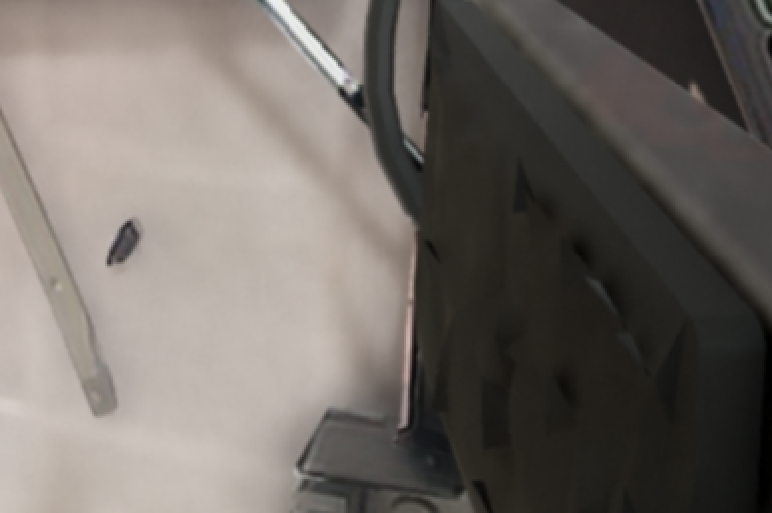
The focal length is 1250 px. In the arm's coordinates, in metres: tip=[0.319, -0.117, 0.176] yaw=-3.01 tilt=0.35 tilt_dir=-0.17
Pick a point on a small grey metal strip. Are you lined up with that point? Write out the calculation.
Small grey metal strip: pixel (24, 203)
Where the gripper would land: (401, 14)
Offset right in the picture ≈ -0.052 m
Offset up in the picture ≈ -0.028 m
Picture right, in the arm's axes = (cos(yaw), sin(yaw)) = (cos(-3.01), sin(-3.01)) = (-0.991, -0.131)
Picture up, in the arm's axes = (-sin(yaw), cos(yaw)) = (0.131, -0.991)
Move = offset right × picture right + offset up × picture up = -0.052 × (-0.991, -0.131) + (-0.028) × (0.131, -0.991) = (0.048, 0.035) m
Goal = tip + move = (0.319, -0.117) + (0.048, 0.035) = (0.367, -0.082) m
Distance to move = √(0.048² + 0.035²) = 0.059 m
Lined up (within 0.02 m)? 0.059 ≥ 0.02, so no
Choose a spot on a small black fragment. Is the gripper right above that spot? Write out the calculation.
Small black fragment: pixel (134, 235)
Where the gripper would land: (401, 14)
Offset right in the picture ≈ -0.035 m
Offset up in the picture ≈ -0.032 m
Picture right, in the arm's axes = (cos(yaw), sin(yaw)) = (cos(-3.01), sin(-3.01)) = (-0.991, -0.131)
Picture up, in the arm's axes = (-sin(yaw), cos(yaw)) = (0.131, -0.991)
Move = offset right × picture right + offset up × picture up = -0.035 × (-0.991, -0.131) + (-0.032) × (0.131, -0.991) = (0.030, 0.036) m
Goal = tip + move = (0.319, -0.117) + (0.030, 0.036) = (0.349, -0.081) m
Distance to move = √(0.030² + 0.036²) = 0.047 m
Lined up (within 0.02 m)? 0.047 ≥ 0.02, so no
